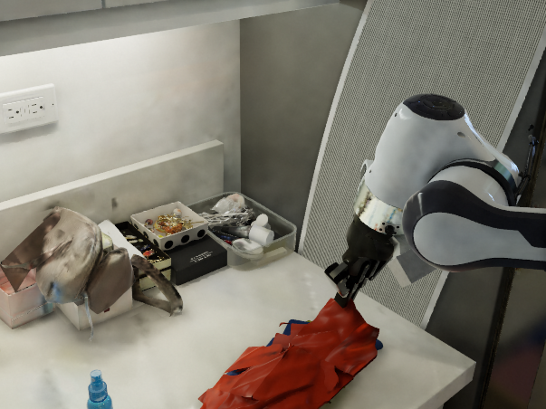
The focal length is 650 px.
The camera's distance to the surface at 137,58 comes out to 45 inches.
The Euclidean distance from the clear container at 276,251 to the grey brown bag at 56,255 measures 16 inches.
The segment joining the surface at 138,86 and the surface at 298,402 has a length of 25 inches.
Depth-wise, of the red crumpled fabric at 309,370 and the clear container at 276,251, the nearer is the red crumpled fabric.
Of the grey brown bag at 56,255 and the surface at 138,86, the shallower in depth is the grey brown bag at 56,255.
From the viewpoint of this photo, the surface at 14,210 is 42 inches away.
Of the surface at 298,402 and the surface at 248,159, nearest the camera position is the surface at 298,402.
